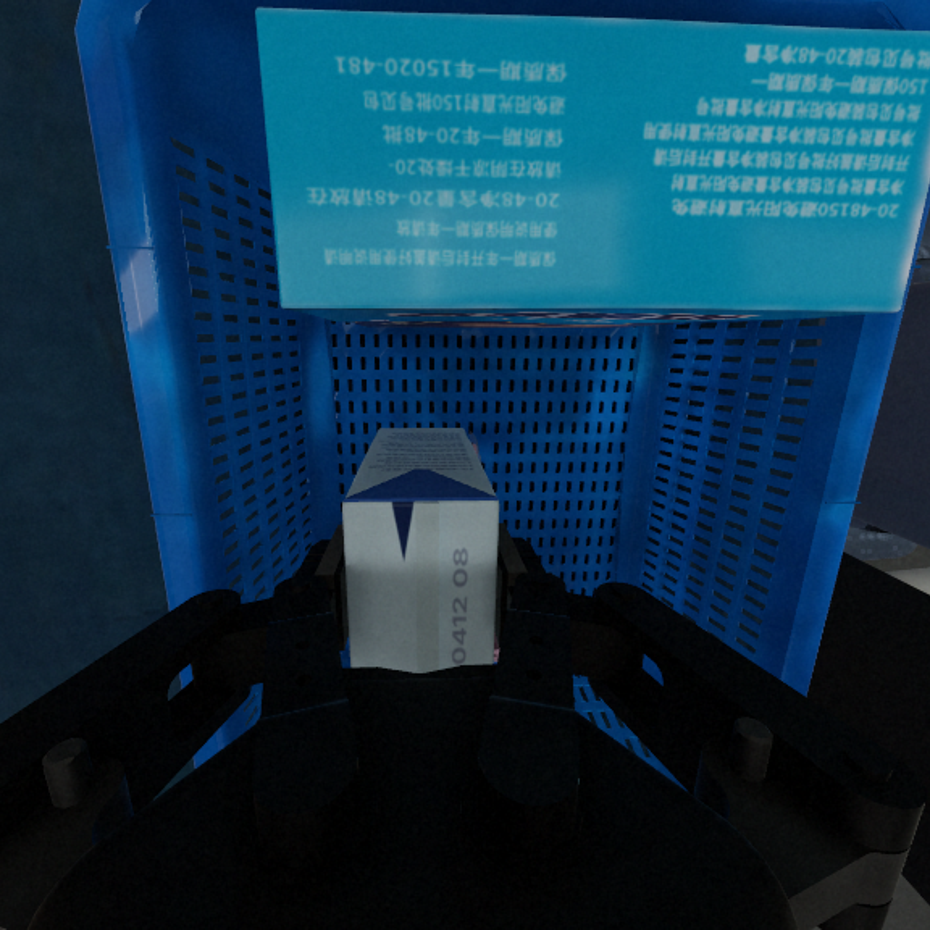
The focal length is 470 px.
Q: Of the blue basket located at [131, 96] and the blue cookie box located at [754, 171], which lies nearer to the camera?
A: the blue cookie box
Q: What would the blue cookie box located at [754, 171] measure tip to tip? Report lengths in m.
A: approx. 0.134 metres
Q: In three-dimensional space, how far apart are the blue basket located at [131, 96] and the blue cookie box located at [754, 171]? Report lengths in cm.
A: approx. 16.5 centimetres
